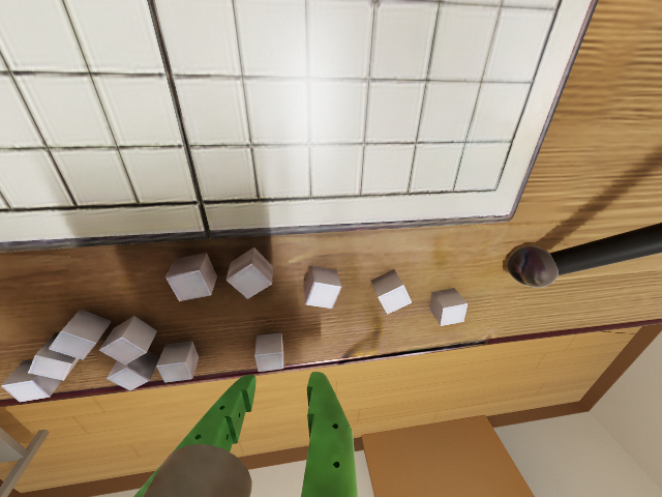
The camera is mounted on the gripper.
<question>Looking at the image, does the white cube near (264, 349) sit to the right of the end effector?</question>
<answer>Nope.</answer>
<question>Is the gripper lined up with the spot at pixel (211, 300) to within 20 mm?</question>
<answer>Nope.</answer>
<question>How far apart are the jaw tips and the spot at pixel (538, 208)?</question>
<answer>116 mm.</answer>
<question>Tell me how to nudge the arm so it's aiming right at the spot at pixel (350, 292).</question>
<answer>Right by 23 mm / up by 23 mm.</answer>
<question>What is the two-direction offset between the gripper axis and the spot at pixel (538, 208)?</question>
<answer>Right by 96 mm / up by 57 mm.</answer>
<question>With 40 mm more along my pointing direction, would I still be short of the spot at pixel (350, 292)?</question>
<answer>Nope.</answer>
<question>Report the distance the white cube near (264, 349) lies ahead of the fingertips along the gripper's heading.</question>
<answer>13 mm.</answer>
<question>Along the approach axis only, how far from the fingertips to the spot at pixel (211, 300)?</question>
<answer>17 mm.</answer>
